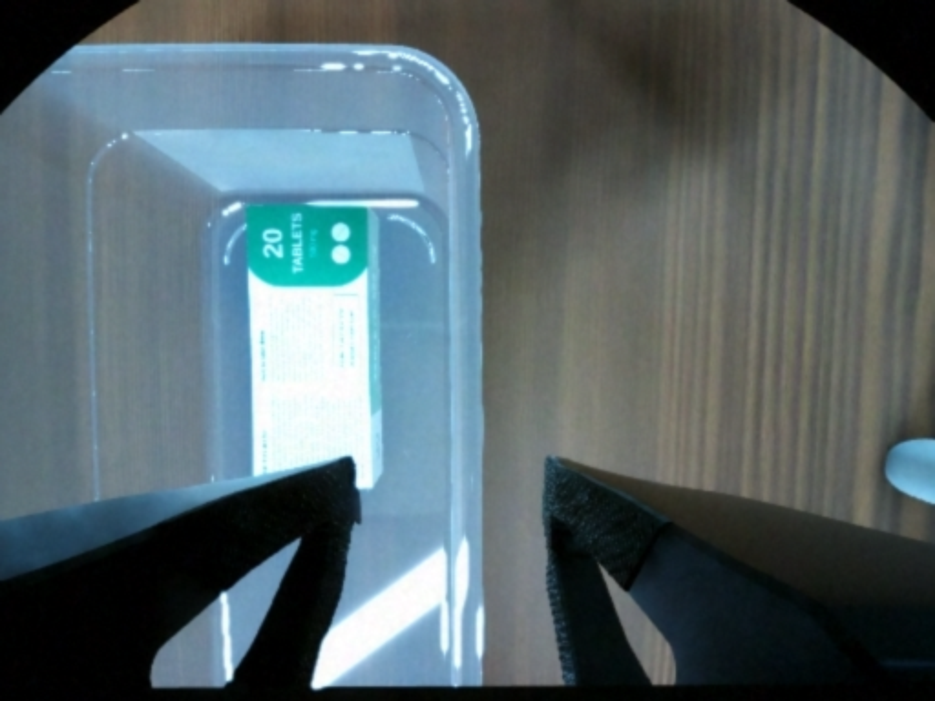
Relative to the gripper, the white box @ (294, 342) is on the left.
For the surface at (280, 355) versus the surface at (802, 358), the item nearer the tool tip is the surface at (280, 355).
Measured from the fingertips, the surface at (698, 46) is 9 inches away.
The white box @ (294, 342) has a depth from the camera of 8 inches.
